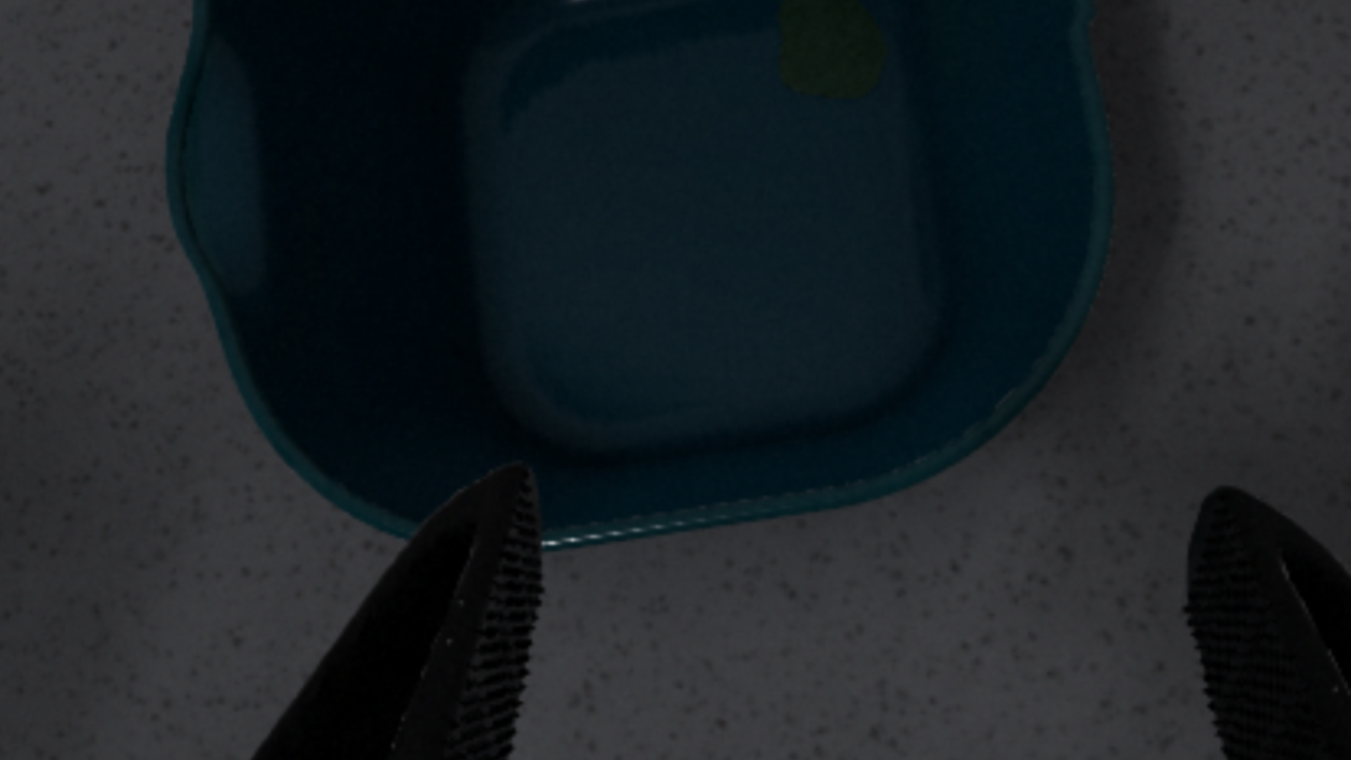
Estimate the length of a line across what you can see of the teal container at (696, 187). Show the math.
True size ~ 22.4 cm
Edges: (163, 158), (1095, 19)
Size in pixels = sqrt((1095 - 163)**2 + (158 - 19)**2) = 942 px
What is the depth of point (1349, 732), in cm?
9.7
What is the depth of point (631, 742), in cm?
37.7
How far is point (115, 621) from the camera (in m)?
0.399
